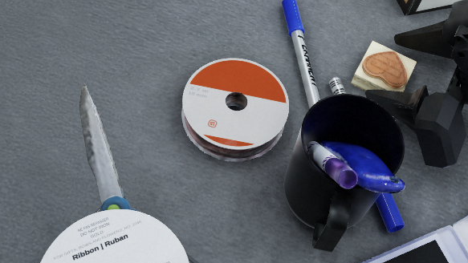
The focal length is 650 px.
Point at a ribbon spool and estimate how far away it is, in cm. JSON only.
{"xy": [116, 246], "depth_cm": 42.7}
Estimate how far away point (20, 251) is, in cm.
50.8
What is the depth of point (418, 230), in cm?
58.0
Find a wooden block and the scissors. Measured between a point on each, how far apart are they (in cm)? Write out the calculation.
Wooden block: at (383, 68), depth ~ 65.3 cm
Scissors: at (111, 195), depth ~ 46.1 cm
Difference in the image plane ~ 23.6 cm
Depth difference = 65.3 - 46.1 = 19.2 cm
Total distance = sqrt(difference in the image plane**2 + depth difference**2) = sqrt(23.6**2 + 19.2**2) = 30.4 cm
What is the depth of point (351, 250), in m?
0.558
